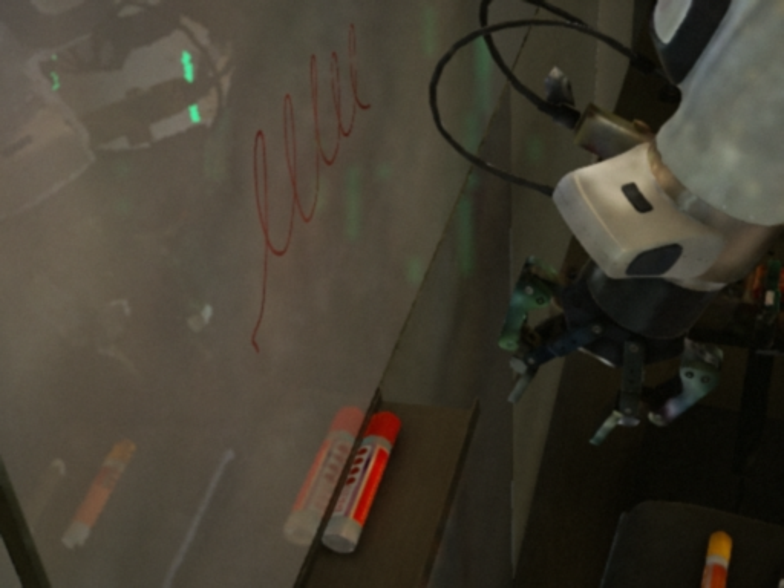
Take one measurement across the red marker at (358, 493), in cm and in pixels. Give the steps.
Physical size ≈ 2.2 cm
Edge pixels: (343, 487), (371, 499)
Apparent size = √((371 − 343)² + (499 − 487)²) = 30 px
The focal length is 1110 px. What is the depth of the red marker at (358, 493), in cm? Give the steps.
Depth = focal length × physical size ÷ apparent size = 1110 × 2.2 ÷ 30 = 81.4 cm
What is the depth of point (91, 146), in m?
0.417
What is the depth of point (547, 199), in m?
1.727
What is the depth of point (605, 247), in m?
0.580
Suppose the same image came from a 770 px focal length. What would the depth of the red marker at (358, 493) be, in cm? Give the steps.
Depth = focal length × physical size ÷ apparent size = 770 × 2.2 ÷ 30 = 56.5 cm
